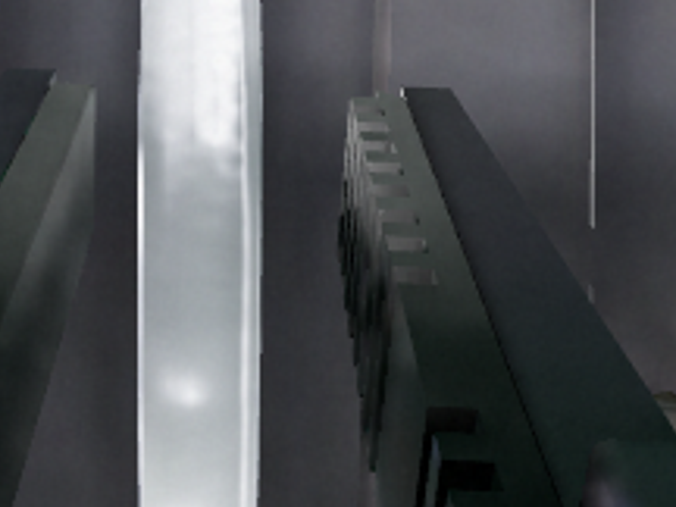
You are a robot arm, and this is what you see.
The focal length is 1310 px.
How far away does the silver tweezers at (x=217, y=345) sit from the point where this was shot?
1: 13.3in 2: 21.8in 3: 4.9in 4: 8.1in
3
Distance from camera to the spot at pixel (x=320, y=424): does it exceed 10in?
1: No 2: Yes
1
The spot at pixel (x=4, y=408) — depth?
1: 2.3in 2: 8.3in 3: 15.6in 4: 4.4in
1
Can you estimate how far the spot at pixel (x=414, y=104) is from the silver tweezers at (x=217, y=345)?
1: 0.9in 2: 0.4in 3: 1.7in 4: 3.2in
3
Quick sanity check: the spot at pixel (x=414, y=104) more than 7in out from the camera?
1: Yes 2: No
2
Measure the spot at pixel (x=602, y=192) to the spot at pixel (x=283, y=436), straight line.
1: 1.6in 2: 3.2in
1
